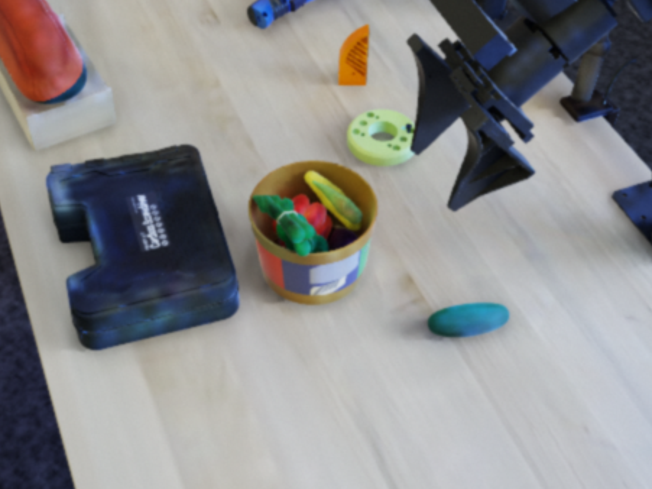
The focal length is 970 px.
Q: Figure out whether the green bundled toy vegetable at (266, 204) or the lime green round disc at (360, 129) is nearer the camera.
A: The green bundled toy vegetable.
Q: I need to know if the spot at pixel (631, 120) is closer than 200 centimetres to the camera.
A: No.
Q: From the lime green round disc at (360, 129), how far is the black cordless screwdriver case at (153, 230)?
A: 32 centimetres.
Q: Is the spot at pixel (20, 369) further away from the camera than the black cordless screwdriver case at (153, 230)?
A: Yes.
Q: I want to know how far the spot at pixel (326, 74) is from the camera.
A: 133 centimetres.
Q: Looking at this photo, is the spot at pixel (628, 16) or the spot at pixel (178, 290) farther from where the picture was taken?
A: The spot at pixel (628, 16).
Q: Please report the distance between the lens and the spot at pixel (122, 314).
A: 99 centimetres.
